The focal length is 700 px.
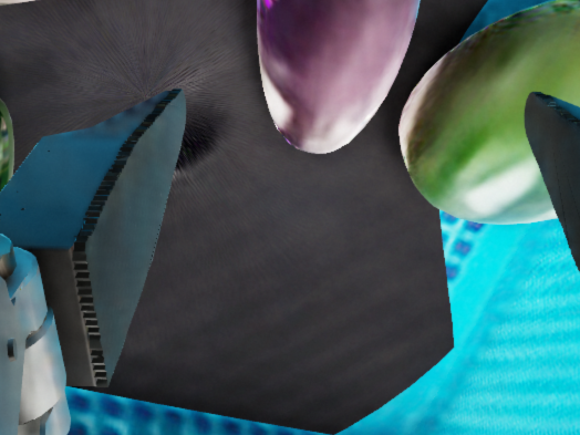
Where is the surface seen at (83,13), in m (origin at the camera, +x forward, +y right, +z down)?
(0.184, -0.055, -0.055)

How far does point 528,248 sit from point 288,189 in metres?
0.09

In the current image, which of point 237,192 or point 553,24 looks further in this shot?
point 237,192

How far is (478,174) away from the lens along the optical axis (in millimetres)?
185

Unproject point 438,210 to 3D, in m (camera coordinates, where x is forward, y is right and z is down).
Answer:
(0.238, 0.051, -0.002)

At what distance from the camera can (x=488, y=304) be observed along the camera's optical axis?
0.26 meters

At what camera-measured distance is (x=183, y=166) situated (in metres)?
0.21

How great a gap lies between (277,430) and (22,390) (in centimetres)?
20.1

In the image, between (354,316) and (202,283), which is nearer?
(202,283)

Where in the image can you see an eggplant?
(325, 43)

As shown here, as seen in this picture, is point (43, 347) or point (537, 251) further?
point (537, 251)

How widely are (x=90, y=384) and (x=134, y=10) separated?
128 millimetres

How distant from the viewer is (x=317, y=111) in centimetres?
18.2

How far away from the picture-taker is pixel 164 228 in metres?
0.22

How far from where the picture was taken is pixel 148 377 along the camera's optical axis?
0.788 ft

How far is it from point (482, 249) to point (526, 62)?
0.292 ft

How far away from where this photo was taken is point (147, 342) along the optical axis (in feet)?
0.77

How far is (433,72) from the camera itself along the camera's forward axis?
7.78 inches
